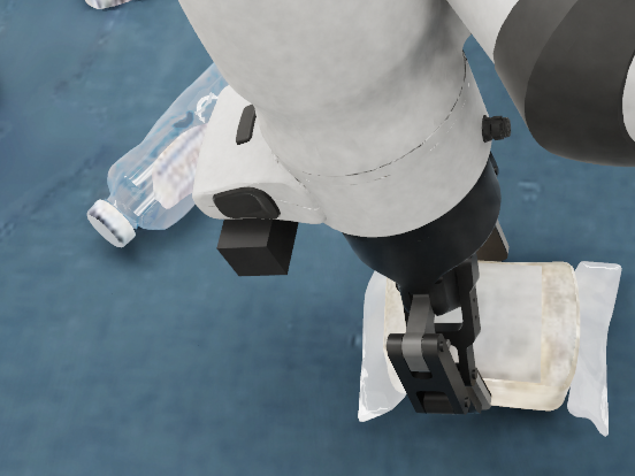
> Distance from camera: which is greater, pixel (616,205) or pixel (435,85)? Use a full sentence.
Of pixel (616,205) and pixel (435,85), the one sitting further away is pixel (616,205).
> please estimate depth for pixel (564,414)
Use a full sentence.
From where the picture was taken, pixel (564,414) is about 24.5 inches away.
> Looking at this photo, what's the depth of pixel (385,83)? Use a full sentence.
From where the picture was taken, pixel (385,83) is about 16.3 inches away.
